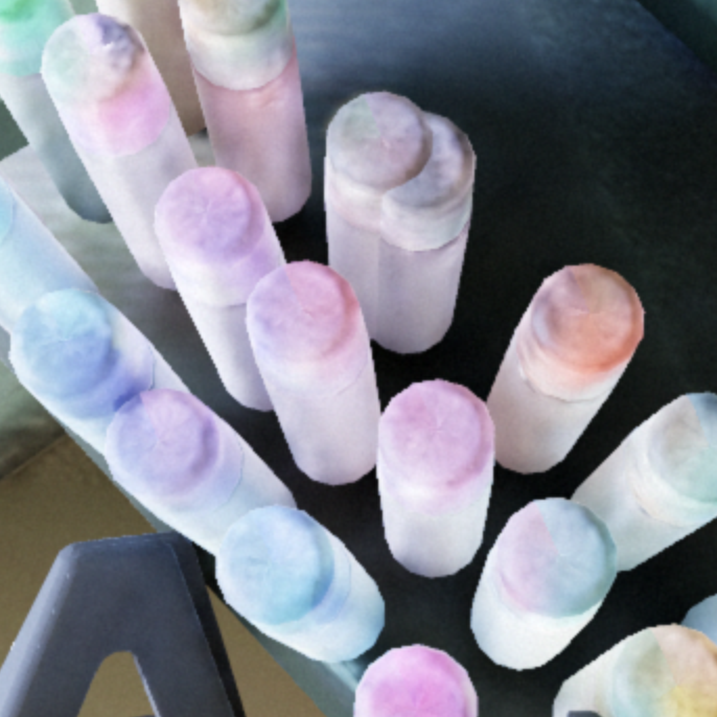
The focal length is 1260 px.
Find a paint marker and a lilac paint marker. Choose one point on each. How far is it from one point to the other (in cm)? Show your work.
Paint marker: pixel (414, 701), depth ≈ 11.6 cm
Lilac paint marker: pixel (189, 488), depth ≈ 12.3 cm
Difference in the image plane ≈ 2.9 cm
Depth difference = 12.3 − 11.6 = 0.7 cm
Total distance = √(difference in the image plane² + depth difference²) = √(2.9² + 0.7²) = 3.0 cm
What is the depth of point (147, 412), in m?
0.124
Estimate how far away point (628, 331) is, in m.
0.125
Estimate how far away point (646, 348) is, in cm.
19.2
